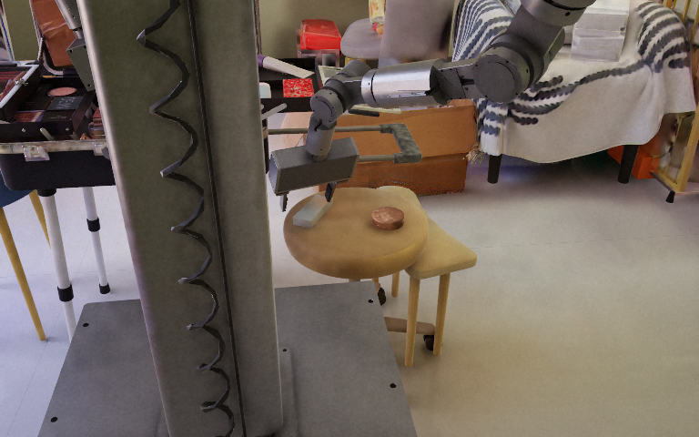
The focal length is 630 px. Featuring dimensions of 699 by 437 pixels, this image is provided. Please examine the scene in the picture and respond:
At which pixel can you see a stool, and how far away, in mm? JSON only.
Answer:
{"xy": [316, 247], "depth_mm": 1299}

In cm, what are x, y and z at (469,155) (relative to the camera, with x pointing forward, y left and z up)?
(219.8, -41.9, 22.2)

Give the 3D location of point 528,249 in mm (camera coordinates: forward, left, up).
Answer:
(2008, -572, -100)

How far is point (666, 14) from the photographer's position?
212.6 cm

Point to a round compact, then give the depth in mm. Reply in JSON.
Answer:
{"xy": [382, 221], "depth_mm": 1342}

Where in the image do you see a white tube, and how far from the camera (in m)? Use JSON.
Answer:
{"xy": [278, 66], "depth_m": 1.382}

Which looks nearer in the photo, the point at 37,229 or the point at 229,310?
the point at 229,310

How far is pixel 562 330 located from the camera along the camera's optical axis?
5.500ft

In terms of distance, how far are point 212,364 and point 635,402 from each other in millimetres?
1159

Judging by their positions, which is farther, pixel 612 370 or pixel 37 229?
pixel 37 229

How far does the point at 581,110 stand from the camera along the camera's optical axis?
7.091 feet

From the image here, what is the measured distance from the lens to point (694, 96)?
2.134m

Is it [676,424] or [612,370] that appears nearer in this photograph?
[676,424]

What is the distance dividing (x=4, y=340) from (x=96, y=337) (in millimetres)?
790

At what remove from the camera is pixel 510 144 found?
219.4 cm

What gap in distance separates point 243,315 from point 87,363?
38.6cm

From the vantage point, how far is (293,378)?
94.7cm

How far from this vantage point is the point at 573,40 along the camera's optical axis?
2.137m

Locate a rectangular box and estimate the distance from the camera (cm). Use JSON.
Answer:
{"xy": [306, 216], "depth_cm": 136.3}

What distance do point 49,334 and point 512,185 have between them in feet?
5.405

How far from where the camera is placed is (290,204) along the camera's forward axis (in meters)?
2.249
